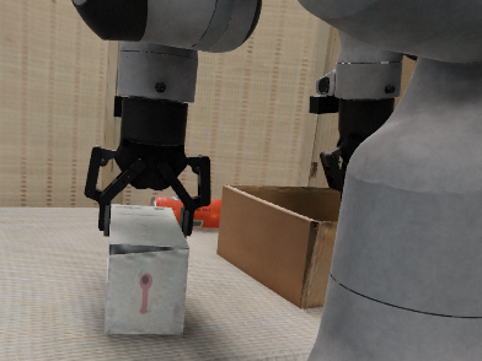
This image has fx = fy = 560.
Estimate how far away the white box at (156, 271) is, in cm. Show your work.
Real size ≈ 8.5 cm
Edge pixels: (106, 268), (188, 273)
Apparent size = √((188 - 106)² + (273 - 268)²) = 82 px
Distance from the camera = focal length × real size / apparent size = 560 × 8.5 / 82 = 58.0 cm
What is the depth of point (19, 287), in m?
0.70
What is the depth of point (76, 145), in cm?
133.7
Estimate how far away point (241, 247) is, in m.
0.86
